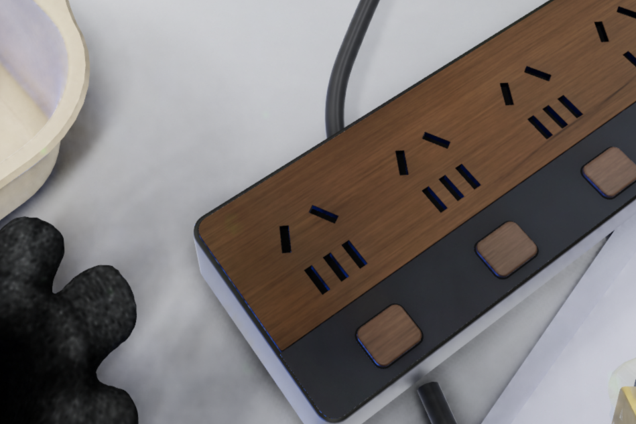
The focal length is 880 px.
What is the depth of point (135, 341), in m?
0.27
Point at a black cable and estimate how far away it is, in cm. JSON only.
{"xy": [435, 394], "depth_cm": 25.1}
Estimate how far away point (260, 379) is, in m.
0.26
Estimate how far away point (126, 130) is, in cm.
30.3
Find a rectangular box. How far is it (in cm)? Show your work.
Pixel: (464, 224)
Edge pixels: (424, 77), (558, 272)
Apparent size = sqrt((558 - 424)**2 + (272 - 77)**2) = 237 px
Real size ~ 7.0 cm
Depth = focal length * real size / apparent size = 880 * 7.0 / 237 = 26.0 cm
